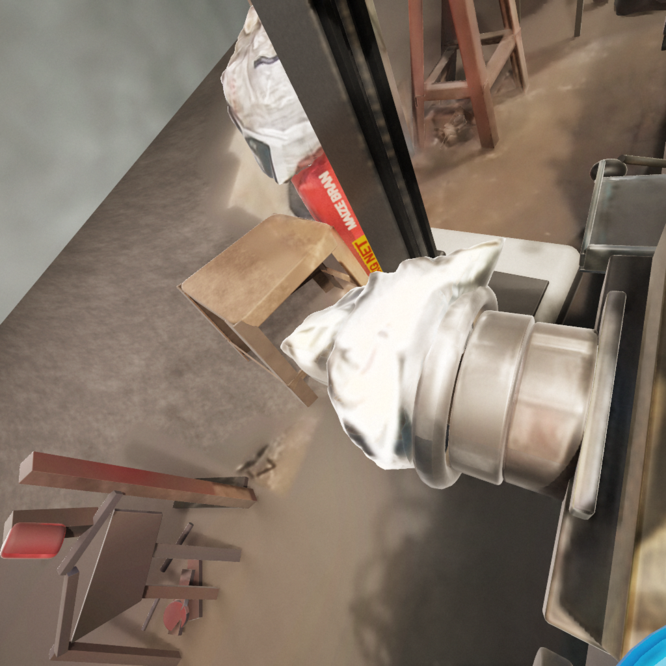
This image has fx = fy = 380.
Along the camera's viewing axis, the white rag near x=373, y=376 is 22.0 centimeters out.
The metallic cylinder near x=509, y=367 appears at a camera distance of 20.8 centimeters.
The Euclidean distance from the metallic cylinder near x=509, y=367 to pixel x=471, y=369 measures 2.0 centimeters.
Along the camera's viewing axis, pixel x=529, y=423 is 20.1 centimeters out.
